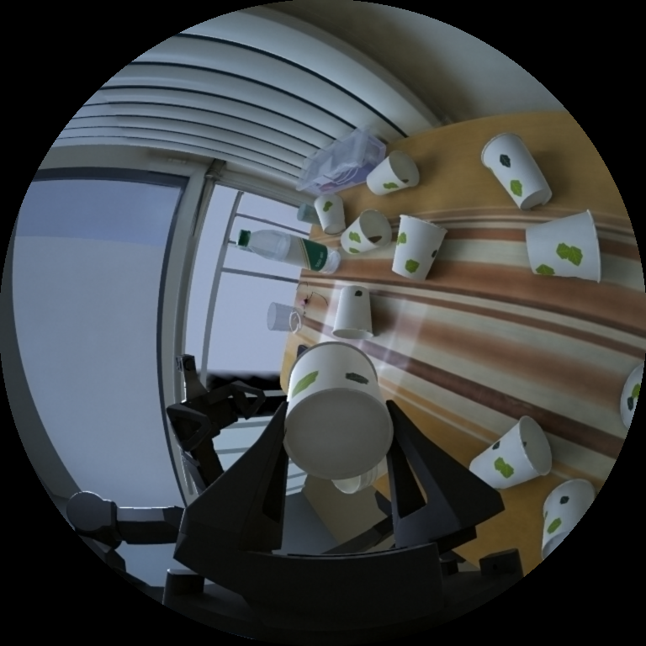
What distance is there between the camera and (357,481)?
26.8 cm

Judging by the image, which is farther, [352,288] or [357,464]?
[352,288]

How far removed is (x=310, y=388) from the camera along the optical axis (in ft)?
0.324

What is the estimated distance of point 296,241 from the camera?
0.424 m

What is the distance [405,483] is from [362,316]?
296mm

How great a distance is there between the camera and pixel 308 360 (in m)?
0.148

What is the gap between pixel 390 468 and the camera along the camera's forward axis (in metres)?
0.092

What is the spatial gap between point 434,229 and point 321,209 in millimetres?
300

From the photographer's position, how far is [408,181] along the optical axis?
33.8cm

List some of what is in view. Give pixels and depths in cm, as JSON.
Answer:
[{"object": "white leaf cup", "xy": [552, 256], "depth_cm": 12.6}, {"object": "slatted panel", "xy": [311, 71], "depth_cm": 20.6}]

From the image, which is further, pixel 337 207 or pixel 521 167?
pixel 337 207

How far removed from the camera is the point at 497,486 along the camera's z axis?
137 millimetres

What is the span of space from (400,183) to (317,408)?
0.373m

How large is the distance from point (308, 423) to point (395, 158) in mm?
435

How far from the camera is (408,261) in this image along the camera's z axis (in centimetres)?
28.1

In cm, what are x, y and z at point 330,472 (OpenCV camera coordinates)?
(0.4, 7.7, 9.7)

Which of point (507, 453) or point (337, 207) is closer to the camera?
point (507, 453)

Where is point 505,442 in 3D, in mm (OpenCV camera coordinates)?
(185, 122, 150)
